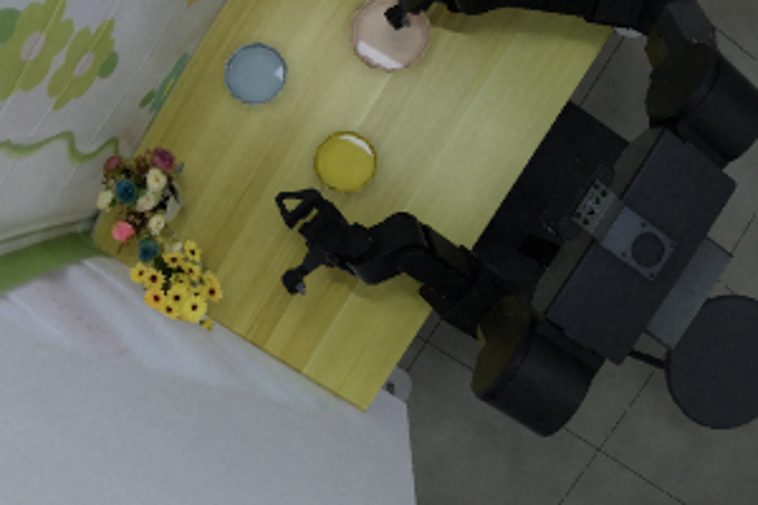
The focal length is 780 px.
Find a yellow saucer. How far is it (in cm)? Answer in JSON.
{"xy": [337, 162], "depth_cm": 131.1}
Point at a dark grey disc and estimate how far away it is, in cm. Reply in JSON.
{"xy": [728, 369], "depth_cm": 168.2}
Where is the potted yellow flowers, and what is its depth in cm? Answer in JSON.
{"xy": [168, 271], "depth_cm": 124.8}
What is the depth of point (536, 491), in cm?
224.0
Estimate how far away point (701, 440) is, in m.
2.205
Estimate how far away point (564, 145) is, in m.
1.784
